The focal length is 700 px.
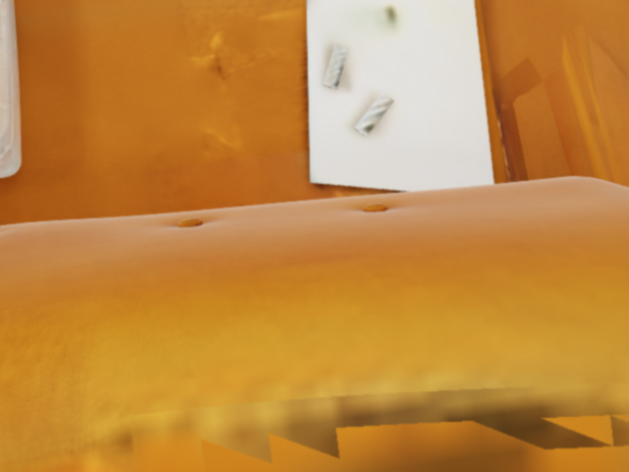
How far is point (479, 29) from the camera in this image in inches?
37.10

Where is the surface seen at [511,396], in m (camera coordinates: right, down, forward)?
(0.102, 0.083, 0.362)

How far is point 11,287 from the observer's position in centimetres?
46.1

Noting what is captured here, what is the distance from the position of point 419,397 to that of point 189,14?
71.7cm

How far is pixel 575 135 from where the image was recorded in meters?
0.79

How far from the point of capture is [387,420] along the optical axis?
0.36m

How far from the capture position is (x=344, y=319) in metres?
0.39

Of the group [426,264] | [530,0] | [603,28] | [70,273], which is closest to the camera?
[426,264]

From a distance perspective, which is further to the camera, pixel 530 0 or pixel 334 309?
pixel 530 0

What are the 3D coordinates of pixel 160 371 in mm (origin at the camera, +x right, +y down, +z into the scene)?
(-83, 73, 376)

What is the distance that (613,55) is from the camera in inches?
30.09

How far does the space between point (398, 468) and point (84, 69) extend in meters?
0.72

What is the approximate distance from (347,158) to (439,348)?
52.6 centimetres

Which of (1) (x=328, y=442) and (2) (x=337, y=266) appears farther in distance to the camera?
(2) (x=337, y=266)

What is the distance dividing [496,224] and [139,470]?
0.968 ft

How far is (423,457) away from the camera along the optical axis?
0.36 m

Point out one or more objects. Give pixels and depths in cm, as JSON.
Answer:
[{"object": "short metal bar", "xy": [383, 106], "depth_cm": 89.0}]

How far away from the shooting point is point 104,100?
893 millimetres
